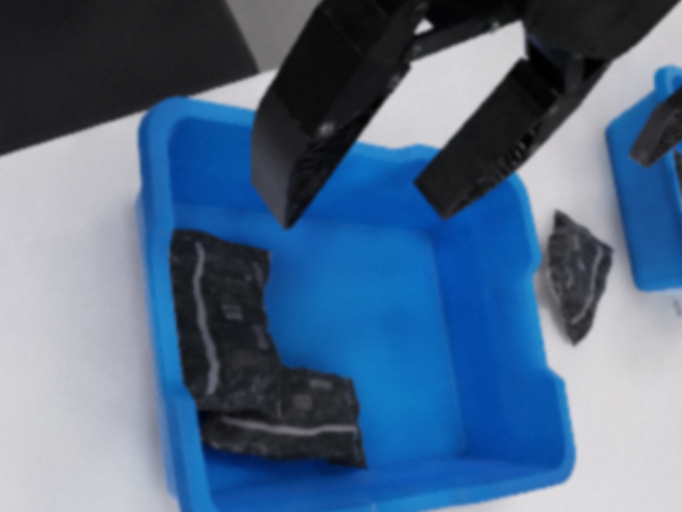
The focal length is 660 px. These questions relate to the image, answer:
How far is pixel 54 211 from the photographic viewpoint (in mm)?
378

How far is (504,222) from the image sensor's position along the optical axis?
55.5 centimetres

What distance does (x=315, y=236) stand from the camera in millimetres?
507

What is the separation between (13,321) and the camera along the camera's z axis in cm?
33.9

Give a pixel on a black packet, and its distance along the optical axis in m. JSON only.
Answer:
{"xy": [578, 253], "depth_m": 0.693}

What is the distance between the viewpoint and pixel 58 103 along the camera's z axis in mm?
956

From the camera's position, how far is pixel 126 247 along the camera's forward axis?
0.402 m

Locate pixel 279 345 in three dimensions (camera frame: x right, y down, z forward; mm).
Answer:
(-44, 63, 452)

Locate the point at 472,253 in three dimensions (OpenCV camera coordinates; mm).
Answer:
(98, 4, 565)

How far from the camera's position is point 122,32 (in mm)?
1072

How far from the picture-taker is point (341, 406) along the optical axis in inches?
17.11
